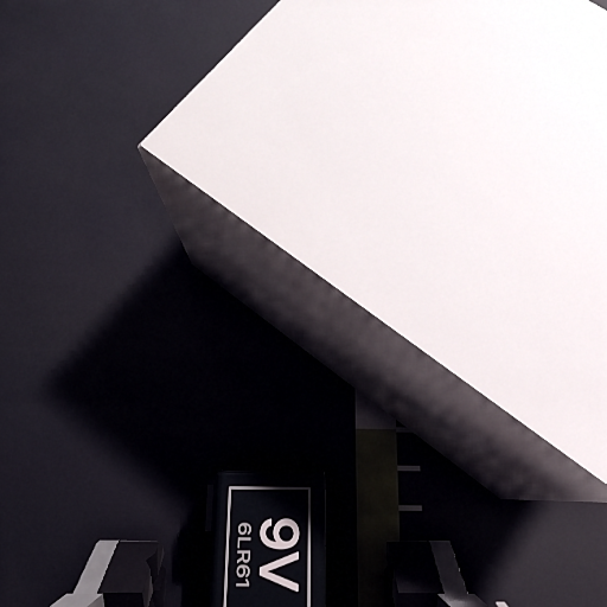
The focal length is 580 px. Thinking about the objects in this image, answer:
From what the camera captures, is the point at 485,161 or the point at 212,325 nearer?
the point at 485,161

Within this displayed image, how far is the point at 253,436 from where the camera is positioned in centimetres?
15.6

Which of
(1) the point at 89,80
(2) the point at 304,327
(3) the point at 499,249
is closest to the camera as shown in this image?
(3) the point at 499,249

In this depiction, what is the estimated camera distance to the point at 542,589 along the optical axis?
14.5 cm

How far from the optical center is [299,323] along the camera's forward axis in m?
0.14

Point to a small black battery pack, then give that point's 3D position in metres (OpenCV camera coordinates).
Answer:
(250,550), at (-0.012, 0.055, 0.129)

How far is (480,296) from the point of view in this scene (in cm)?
10.2

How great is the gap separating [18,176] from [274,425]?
111 mm

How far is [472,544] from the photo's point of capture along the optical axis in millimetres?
148

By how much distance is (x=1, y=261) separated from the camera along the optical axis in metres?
0.17

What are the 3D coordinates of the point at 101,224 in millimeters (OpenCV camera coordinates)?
(-61, -24, 174)

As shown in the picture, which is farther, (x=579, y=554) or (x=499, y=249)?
(x=579, y=554)

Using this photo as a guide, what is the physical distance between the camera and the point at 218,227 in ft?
0.39

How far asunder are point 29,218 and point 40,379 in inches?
1.97

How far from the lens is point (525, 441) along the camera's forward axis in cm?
10.0

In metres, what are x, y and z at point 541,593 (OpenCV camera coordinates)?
(0.060, 0.073, 0.145)

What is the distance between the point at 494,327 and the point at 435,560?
6.0cm

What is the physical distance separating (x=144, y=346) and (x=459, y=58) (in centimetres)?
10.9
